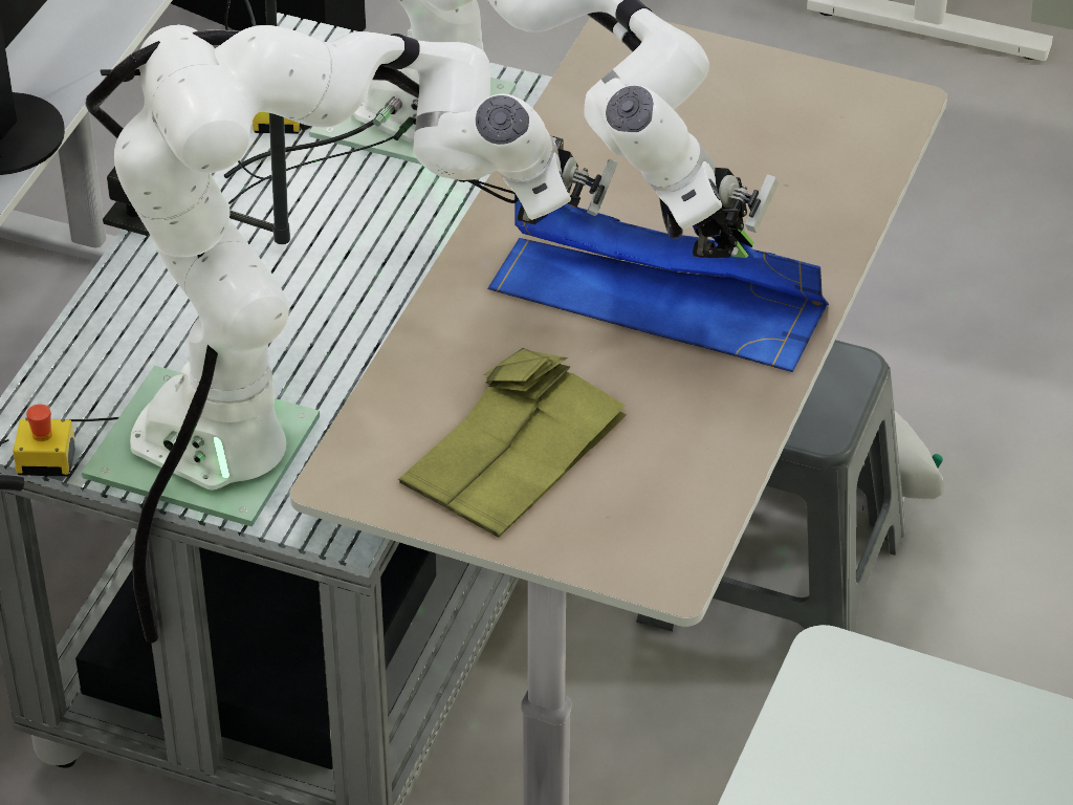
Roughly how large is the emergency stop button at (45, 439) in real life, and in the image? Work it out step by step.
Actual span ~ 8.9 cm
Opposite edges: (15, 439), (75, 440)
Apparent span = sqrt((75 - 15)**2 + (440 - 439)**2) = 60 px
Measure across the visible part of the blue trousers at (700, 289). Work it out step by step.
Actual span ~ 46.8 cm
Opposite edges: (517, 240), (818, 321)
Apparent span = sqrt((818 - 517)**2 + (321 - 240)**2) = 312 px
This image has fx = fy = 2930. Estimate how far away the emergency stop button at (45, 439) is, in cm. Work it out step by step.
Distance from the camera = focal length * actual span / apparent span = 2930 * 8.9 / 60 = 434.6 cm
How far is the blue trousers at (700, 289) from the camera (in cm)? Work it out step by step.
Distance from the camera = focal length * actual span / apparent span = 2930 * 46.8 / 312 = 439.5 cm
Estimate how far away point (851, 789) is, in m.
3.649
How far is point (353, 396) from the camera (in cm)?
413.5
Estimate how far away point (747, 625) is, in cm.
501.0
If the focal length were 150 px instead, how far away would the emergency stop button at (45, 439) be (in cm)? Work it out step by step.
Distance from the camera = focal length * actual span / apparent span = 150 * 8.9 / 60 = 22.2 cm
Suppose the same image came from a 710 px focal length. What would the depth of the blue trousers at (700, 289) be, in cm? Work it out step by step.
Distance from the camera = focal length * actual span / apparent span = 710 * 46.8 / 312 = 106.5 cm
